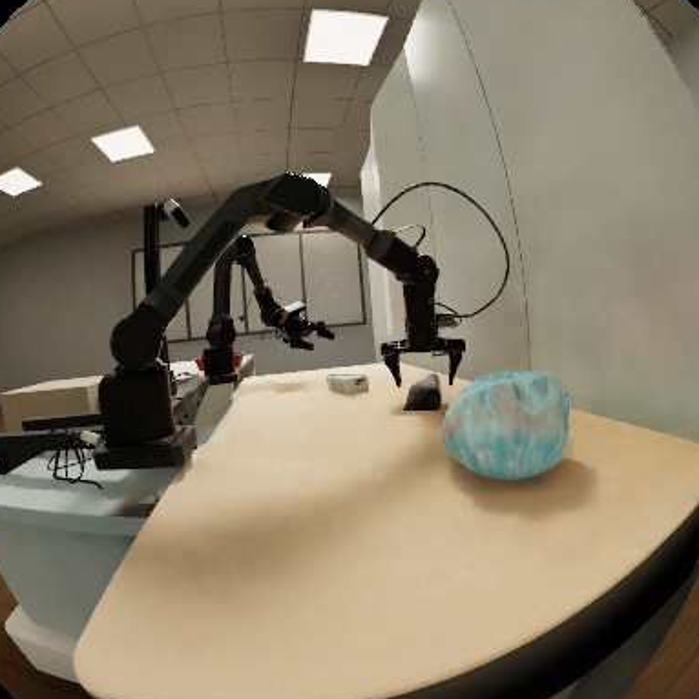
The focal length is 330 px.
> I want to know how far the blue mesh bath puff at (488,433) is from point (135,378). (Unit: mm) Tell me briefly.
approx 377 mm
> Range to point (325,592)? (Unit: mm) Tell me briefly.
Roughly 171 mm from the viewpoint.
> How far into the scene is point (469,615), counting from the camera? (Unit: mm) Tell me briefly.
Close to 136 mm.
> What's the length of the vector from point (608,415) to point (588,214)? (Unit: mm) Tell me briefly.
approx 315 mm
